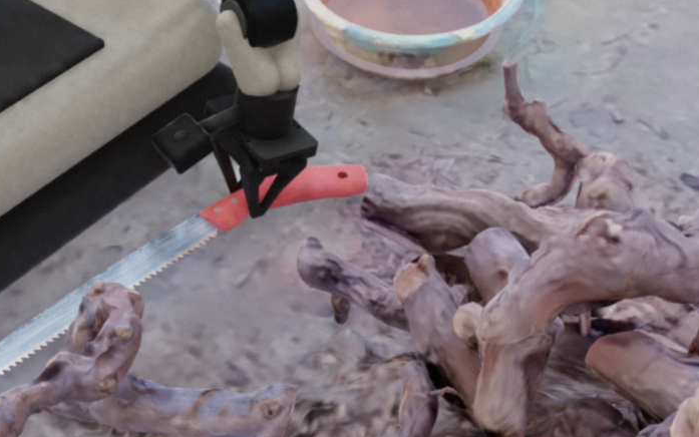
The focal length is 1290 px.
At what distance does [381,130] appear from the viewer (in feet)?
4.603

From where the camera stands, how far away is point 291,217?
4.281 feet

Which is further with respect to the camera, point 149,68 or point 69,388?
point 149,68

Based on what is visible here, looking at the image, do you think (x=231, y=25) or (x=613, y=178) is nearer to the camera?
(x=613, y=178)

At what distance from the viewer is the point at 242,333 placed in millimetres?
1194

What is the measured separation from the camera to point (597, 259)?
775 millimetres

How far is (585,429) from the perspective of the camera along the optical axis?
2.786 feet

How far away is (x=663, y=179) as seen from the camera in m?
1.358

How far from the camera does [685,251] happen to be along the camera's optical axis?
80.8 centimetres

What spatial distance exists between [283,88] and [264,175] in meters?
0.084

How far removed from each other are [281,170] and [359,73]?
0.294 m

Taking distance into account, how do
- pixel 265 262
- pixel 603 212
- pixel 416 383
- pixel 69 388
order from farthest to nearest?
pixel 265 262
pixel 69 388
pixel 416 383
pixel 603 212

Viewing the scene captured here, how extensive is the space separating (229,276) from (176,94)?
18.1cm

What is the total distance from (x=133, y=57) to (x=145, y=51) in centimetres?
1.4

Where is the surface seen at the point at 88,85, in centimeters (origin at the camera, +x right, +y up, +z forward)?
(-23.0, 11.7, 114.5)

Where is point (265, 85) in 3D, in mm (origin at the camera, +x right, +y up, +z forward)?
(-76, 119, 1166)

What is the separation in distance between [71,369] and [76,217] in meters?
0.224

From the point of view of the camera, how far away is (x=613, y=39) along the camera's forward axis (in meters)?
1.543

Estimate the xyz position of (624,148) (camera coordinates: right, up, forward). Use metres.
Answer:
(0.296, 0.075, 1.394)

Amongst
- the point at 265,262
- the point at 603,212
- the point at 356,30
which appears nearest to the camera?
the point at 603,212

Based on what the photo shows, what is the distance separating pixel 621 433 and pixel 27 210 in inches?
22.53

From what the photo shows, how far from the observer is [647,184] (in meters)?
1.352
